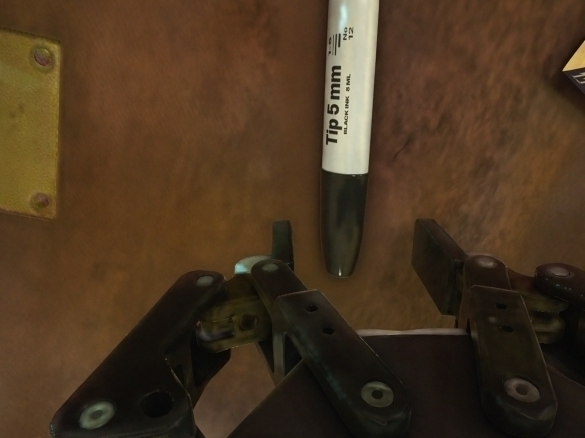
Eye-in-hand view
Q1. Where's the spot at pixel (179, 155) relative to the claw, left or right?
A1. Left

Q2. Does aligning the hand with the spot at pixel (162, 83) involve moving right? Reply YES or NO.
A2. NO

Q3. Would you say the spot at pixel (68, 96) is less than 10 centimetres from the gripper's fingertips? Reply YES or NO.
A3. NO

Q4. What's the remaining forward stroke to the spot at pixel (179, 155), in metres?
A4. 0.032 metres

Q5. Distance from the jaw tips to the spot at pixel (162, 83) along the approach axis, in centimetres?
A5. 3.2 centimetres

